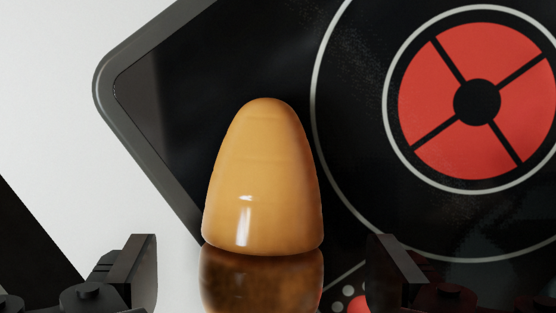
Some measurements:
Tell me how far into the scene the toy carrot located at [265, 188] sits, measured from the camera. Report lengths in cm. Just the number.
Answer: 15.4
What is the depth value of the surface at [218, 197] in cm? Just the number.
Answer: 16.0
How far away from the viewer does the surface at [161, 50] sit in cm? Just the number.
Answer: 18.0
